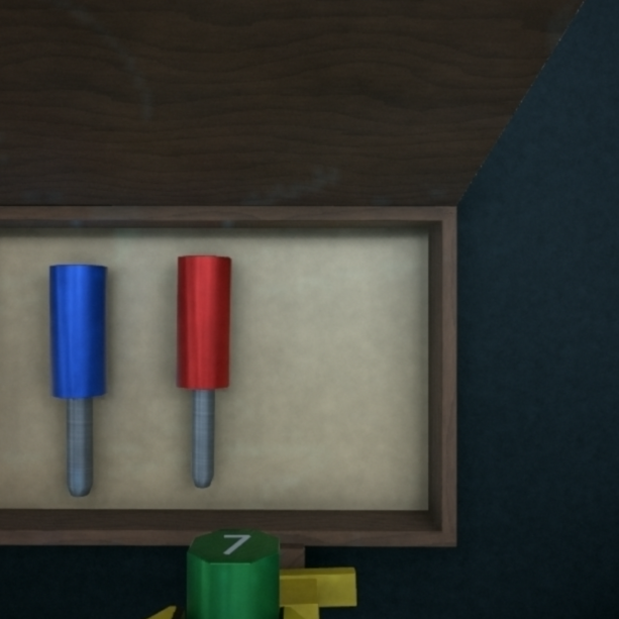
Q: What is the distance between the camera and the pin at (81, 326)? Answer in a sentence.
A: The depth of the pin at (81, 326) is 8.4 in.
Q: Okay, the surface at (135, 191) versus the surface at (334, 483): which one's closer to the camera? Answer in a sentence.
A: Looking at the surface at (135, 191) and the surface at (334, 483), the camera sits closer to the surface at (135, 191).
Q: Find the distance between the surface at (328, 403) and the camera. Answer in a sentence.
A: The surface at (328, 403) sits 9.1 in from the camera.
Q: Depth of the surface at (247, 81) from the viewer? Answer in a sentence.
A: The z-distance from the camera to the surface at (247, 81) is 5.5 in.
Q: the depth at the surface at (157, 325)? Answer in a sentence.
A: The estimated depth of the surface at (157, 325) from the camera is 9.1 in.
Q: the camera and the surface at (518, 596) less than 20 in apart? Reply YES or NO.
A: YES.
